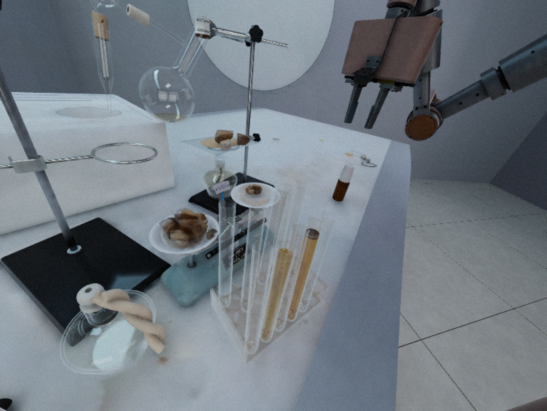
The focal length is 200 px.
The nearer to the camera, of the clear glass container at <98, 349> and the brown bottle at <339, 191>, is the clear glass container.
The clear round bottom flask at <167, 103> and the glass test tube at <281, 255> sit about 14.1 in from each other.
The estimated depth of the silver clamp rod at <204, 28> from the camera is 14.4 in.
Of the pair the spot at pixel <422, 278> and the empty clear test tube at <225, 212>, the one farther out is the spot at pixel <422, 278>.
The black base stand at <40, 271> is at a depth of 10.8 in.
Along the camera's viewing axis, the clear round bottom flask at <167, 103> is 14.4 in out.
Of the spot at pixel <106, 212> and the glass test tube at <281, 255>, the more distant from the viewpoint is the spot at pixel <106, 212>.
